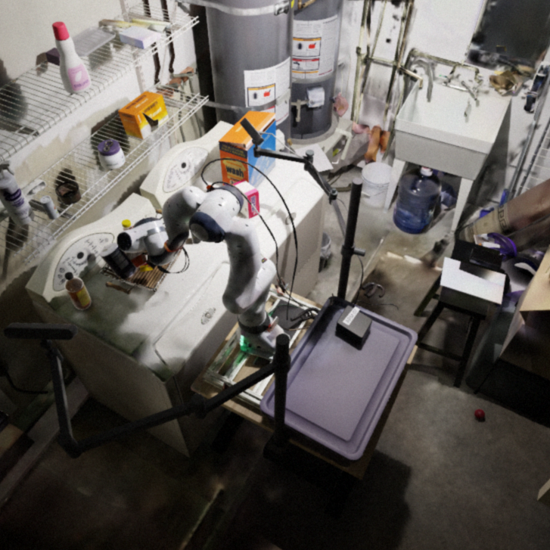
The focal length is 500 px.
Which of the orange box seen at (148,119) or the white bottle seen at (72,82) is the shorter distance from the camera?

The white bottle, it seems.

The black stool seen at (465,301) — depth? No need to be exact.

2.4 metres.

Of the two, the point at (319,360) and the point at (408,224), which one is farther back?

Probably the point at (408,224).

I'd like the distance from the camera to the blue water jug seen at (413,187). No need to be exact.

3.3 metres.

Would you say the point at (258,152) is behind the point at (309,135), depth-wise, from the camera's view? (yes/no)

No

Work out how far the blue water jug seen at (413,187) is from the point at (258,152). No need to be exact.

1.5 metres or so.

